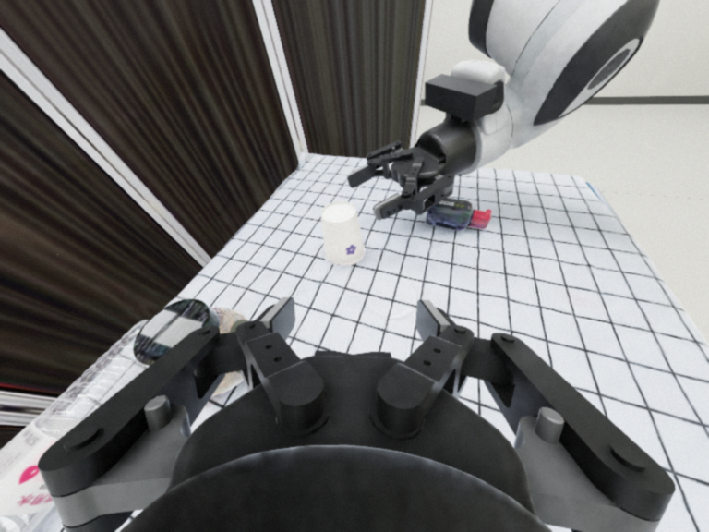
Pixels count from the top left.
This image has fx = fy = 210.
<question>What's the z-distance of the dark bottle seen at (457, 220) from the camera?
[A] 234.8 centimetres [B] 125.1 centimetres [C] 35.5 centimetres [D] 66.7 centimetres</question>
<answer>C</answer>
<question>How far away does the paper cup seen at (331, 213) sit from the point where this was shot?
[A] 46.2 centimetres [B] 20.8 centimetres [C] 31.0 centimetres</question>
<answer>C</answer>
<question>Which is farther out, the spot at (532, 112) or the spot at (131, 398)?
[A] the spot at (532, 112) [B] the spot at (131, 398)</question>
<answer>A</answer>
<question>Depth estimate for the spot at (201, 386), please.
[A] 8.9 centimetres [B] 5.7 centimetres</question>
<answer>A</answer>
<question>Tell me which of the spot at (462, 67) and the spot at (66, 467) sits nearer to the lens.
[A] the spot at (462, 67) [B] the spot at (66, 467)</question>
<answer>B</answer>
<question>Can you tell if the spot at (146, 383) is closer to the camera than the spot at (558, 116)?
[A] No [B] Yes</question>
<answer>B</answer>
